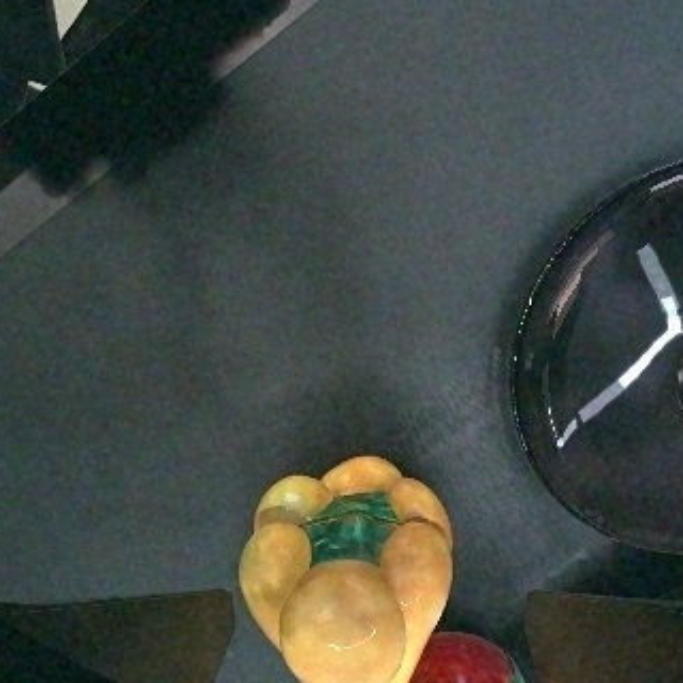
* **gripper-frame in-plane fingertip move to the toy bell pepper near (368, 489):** left by 0.3cm and up by 2.4cm
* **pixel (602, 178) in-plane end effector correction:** right by 6.0cm and up by 10.3cm
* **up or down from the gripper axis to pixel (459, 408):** up
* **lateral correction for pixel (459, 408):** right
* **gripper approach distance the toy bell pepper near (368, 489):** 1.3cm
